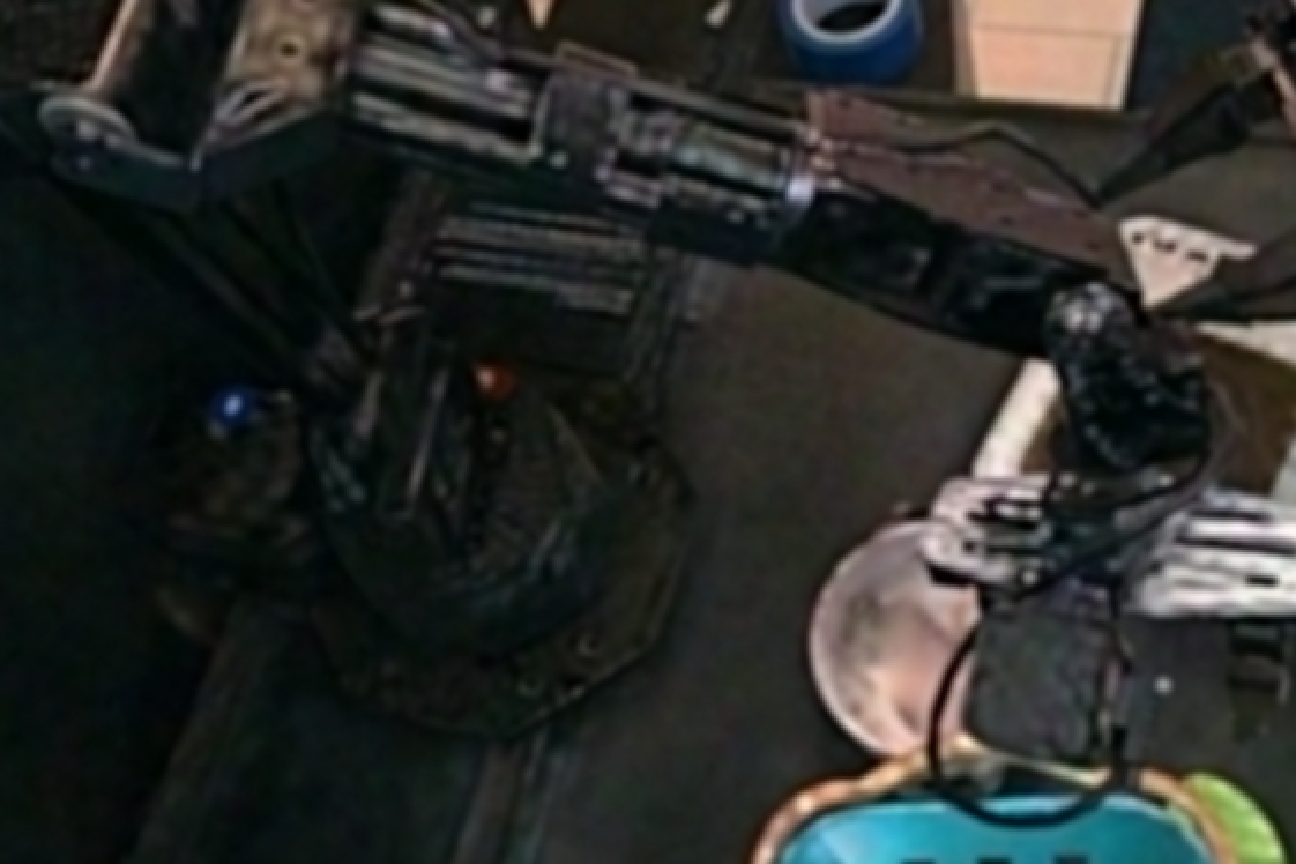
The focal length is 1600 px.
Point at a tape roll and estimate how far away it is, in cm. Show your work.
Pixel: (818, 65)
Edge pixels: (783, 29), (916, 7)
Size in the image = √((916 − 783)² + (29 − 7)²) = 135 px
Actual size ≈ 9.9 cm
Distance from the camera = focal length × actual size ÷ size in the image = 1600 × 9.9 ÷ 135 = 117.3 cm
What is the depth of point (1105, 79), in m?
1.84
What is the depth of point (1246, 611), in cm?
54.5
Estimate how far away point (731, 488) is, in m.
0.85
